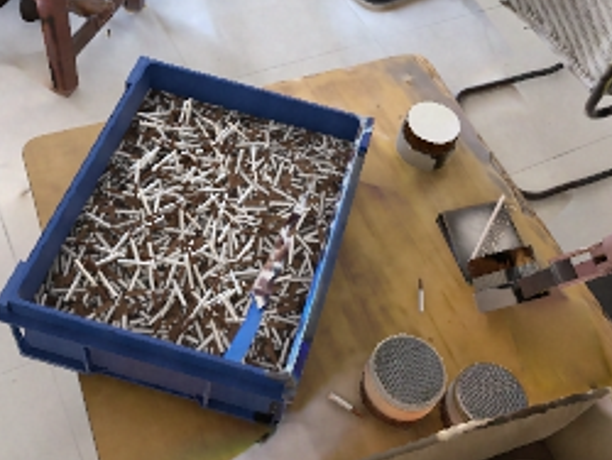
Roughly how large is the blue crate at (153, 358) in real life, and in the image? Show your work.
Actual size ≈ 37.2 cm
Edge pixels: (136, 383), (224, 78)
Apparent size = √((224 - 136)² + (383 - 78)²) = 317 px
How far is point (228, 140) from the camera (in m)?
0.888
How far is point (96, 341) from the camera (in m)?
0.698
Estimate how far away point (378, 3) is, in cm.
243.4
